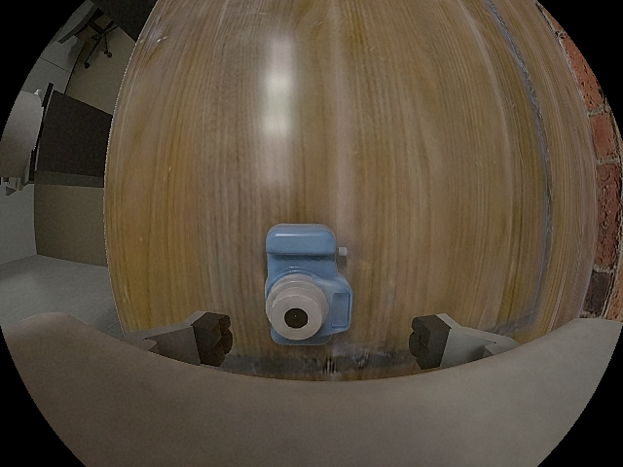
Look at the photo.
### What's the camera's distance to the surface at column 120, row 274? Tell me briefly.
Roughly 0.156 metres from the viewpoint.

### Less than 0.3 metres between the lens and the surface at column 452, row 257? Write 1 for yes and 0 for no.
1

### camera to the surface at column 146, row 302 distance pls
Tell me briefly.
Estimated at 0.159 metres.

### Find the depth of the surface at column 324, row 147. Answer in a sentence.
I'd say 0.149 metres.

### Depth reading at the surface at column 199, row 262? Tell me briefly.
0.156 metres.

